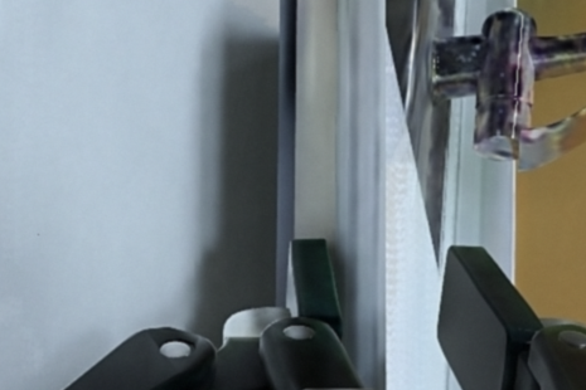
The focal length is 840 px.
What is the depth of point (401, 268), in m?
0.453
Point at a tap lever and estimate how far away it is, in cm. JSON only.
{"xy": [532, 156], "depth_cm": 63.3}
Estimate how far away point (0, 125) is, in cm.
11.5
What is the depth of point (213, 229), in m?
0.191
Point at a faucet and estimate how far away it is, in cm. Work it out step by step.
Position in the image: (485, 71)
Edges: (432, 84), (534, 84)
Size in pixels = 534 − 432 = 102 px
Actual size ≈ 7.8 cm
Depth = focal length × actual size ÷ size in pixels = 840 × 7.8 ÷ 102 = 64.2 cm
